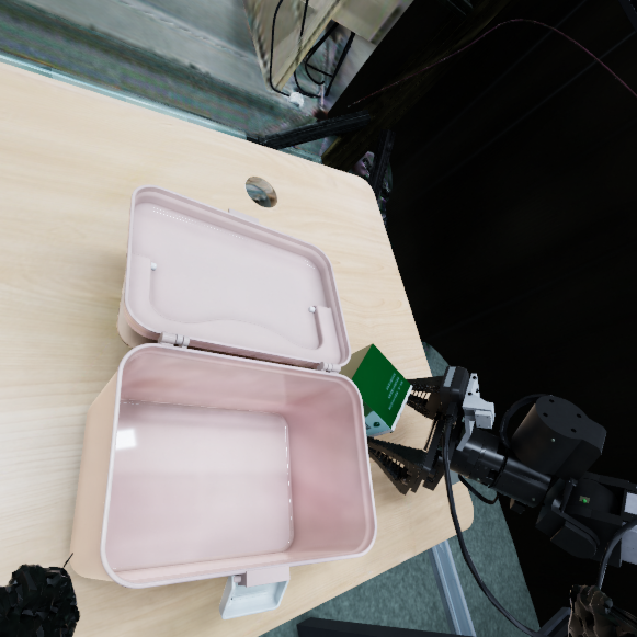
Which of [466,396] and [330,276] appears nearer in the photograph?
[466,396]

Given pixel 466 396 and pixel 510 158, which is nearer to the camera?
pixel 466 396

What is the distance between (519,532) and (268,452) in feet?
4.88

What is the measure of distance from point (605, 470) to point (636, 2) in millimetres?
1230

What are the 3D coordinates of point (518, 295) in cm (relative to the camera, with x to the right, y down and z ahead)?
(65.0, -7.2, 145.4)

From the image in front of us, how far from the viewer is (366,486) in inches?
15.41

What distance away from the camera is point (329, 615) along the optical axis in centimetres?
107.5

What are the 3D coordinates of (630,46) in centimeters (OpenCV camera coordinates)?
(85.7, -74.1, 124.9)

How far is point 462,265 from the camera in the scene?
160.8 centimetres

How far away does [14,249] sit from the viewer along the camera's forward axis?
41.9 cm

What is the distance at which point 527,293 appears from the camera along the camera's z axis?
1445mm

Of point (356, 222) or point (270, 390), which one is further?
point (356, 222)

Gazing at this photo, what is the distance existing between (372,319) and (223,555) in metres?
0.38

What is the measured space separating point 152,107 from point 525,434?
1378mm

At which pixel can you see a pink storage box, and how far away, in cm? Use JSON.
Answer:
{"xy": [238, 432], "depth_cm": 46.8}

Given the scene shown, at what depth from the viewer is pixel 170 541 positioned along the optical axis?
1.274 ft

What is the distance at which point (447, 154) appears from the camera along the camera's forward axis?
174.9 centimetres

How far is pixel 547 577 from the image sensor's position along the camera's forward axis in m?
1.48
